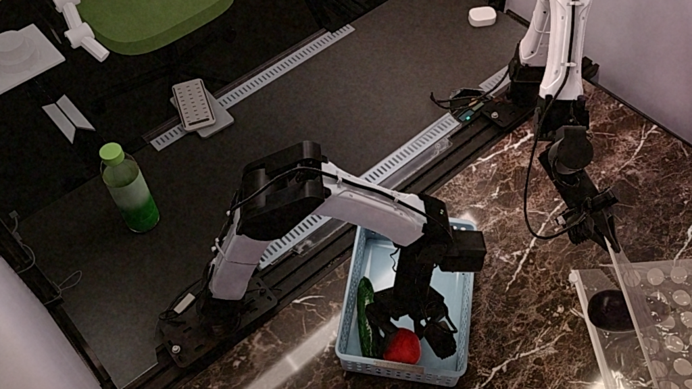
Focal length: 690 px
(1) Next: depth of the grey slab at (224, 117) minus depth of the spot at pixel (484, 306).
Solution: The gap is 0.27 metres.
(2) Can you tell how far the beige slab at (201, 112) is from the camera?
Solution: I'd say 1.50 metres.
(3) I'm trying to figure out how much farther back the spot at pixel (212, 146) is than the green bottle at (128, 198). Any idea?
Solution: Around 0.22 metres, I think.
(4) Estimate the distance that separates the white container at (486, 14) and the green bottle at (128, 198).
Solution: About 0.94 metres.
(5) Estimate the camera's range to the white container at (486, 14).
Solution: I'd say 1.65 metres.
